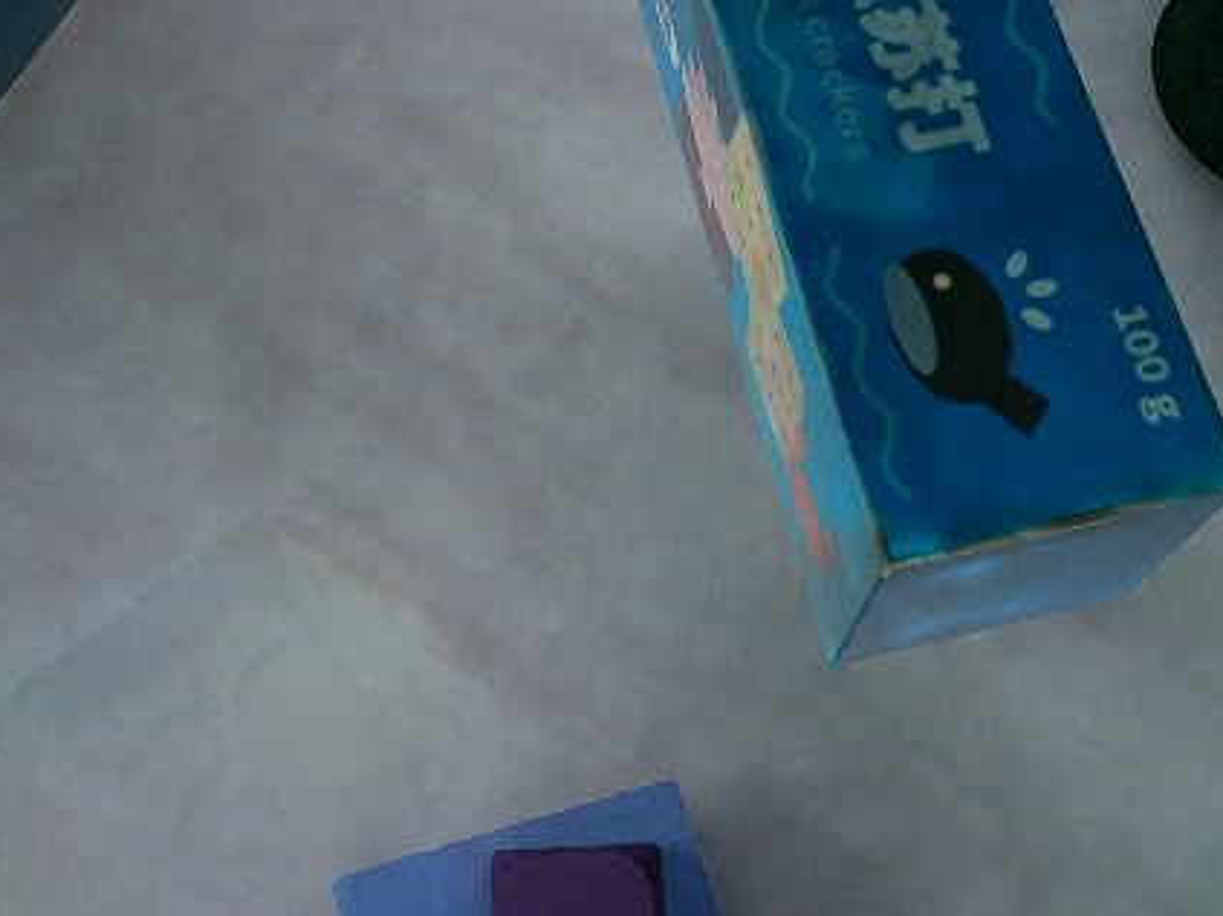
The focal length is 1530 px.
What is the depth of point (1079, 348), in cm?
20.9
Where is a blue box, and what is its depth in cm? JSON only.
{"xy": [993, 426], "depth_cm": 20.6}
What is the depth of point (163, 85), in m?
0.430
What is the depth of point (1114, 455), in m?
0.204
